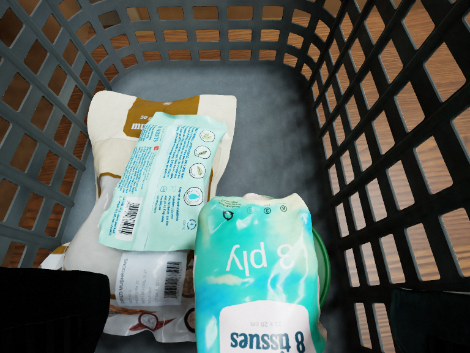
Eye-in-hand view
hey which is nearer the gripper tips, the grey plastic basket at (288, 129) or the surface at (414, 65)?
surface at (414, 65)
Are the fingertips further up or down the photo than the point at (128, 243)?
down
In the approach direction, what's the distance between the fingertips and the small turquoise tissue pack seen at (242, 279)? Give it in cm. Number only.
3
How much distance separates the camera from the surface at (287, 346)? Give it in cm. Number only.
9
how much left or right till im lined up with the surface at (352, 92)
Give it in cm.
right 9
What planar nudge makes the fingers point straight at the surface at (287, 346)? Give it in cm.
right 1 / down 2
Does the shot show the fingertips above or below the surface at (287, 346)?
above
